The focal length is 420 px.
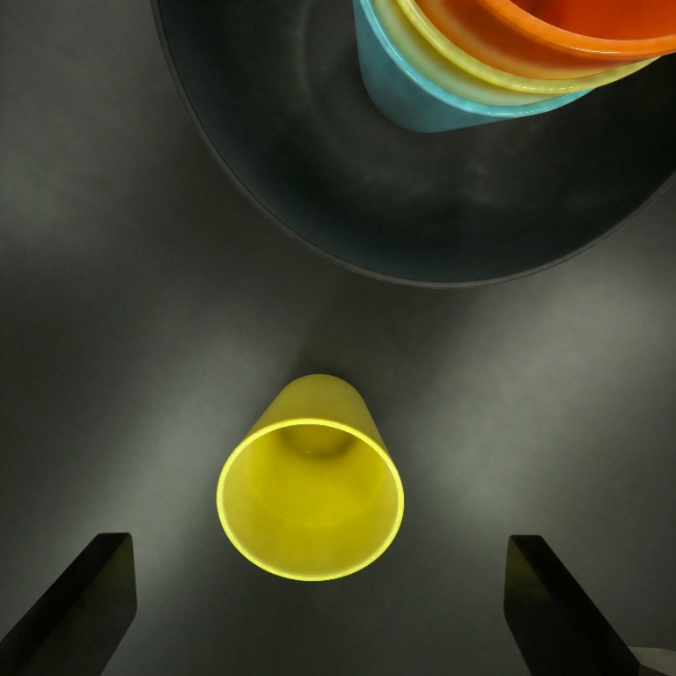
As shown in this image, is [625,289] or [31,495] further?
[31,495]

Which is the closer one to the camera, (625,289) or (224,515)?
(224,515)

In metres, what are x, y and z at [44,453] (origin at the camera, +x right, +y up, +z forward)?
(-0.183, -0.072, 0.264)

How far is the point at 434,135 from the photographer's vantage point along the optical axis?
18.0 cm

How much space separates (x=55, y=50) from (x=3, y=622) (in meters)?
0.369

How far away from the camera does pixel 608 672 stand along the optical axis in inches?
2.42

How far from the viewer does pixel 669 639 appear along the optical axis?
0.299 m

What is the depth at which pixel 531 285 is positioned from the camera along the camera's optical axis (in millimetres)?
233

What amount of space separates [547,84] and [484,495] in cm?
24.5

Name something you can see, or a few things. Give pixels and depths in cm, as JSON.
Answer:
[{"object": "yellow cup", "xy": [297, 466], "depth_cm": 24.5}, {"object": "blue cup", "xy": [445, 108], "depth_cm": 10.6}]

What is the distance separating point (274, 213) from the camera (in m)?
0.129

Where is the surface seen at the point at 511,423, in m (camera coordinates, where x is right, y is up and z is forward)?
(0.105, -0.052, 0.256)

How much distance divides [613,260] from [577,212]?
0.102m

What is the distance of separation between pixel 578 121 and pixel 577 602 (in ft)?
0.556

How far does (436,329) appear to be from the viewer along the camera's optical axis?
24.1 cm

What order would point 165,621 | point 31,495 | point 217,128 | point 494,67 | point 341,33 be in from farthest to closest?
point 165,621 > point 31,495 > point 341,33 > point 217,128 > point 494,67

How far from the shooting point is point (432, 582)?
28.7 cm

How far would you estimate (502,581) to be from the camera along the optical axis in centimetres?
28.7
